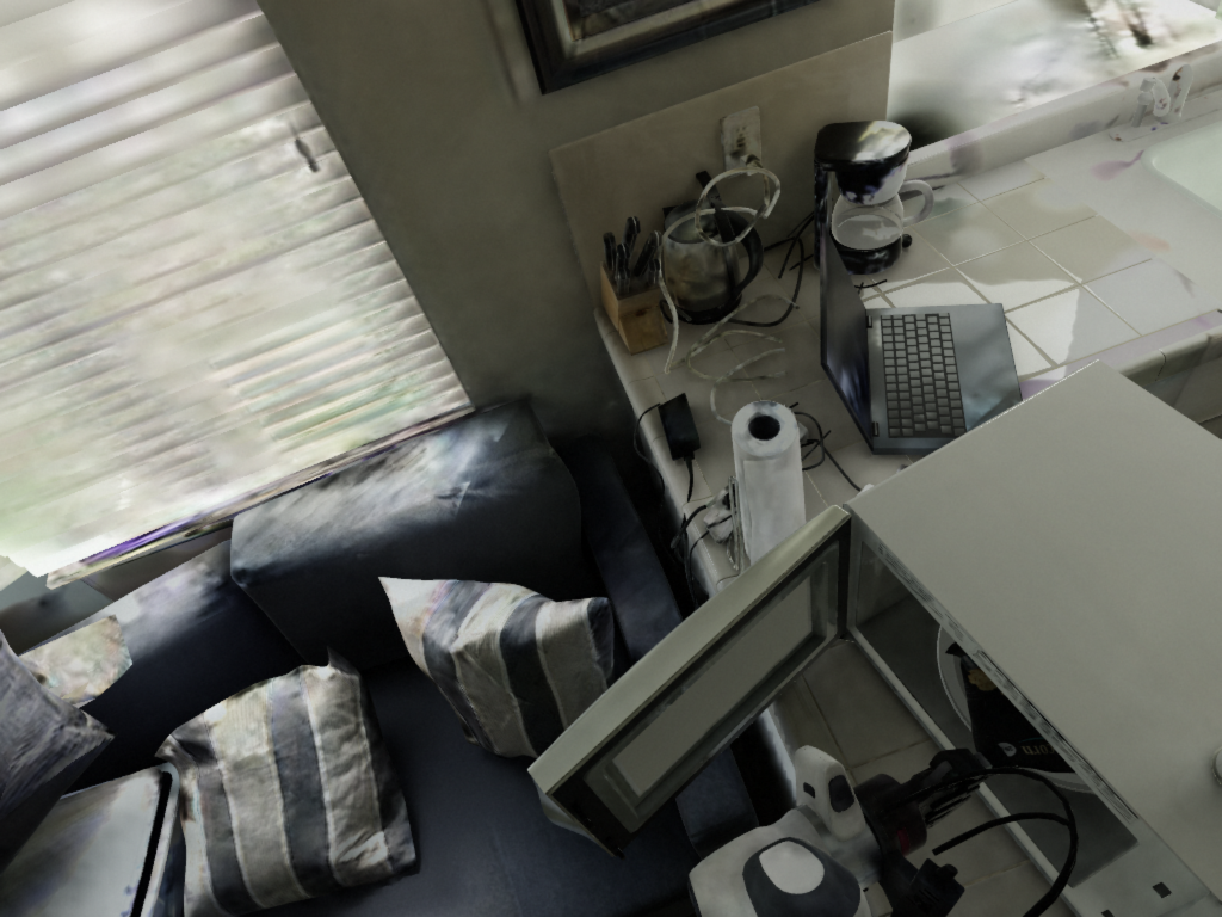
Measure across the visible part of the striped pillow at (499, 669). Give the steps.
Real span ≈ 36.7 cm
Edge pixels: (418, 667), (614, 674)
Span in pixels = √((614 - 418)² + (674 - 667)²) = 196 px
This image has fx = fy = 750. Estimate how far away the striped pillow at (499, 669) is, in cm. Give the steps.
Distance from the camera = focal length · real span / span in pixels = 750 · 36.7 / 196 = 140.4 cm
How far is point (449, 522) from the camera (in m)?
1.517
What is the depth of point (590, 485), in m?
1.674
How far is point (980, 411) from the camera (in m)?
1.204
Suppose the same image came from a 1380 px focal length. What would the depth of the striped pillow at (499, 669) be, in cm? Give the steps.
Distance from the camera = focal length · real span / span in pixels = 1380 · 36.7 / 196 = 258.4 cm
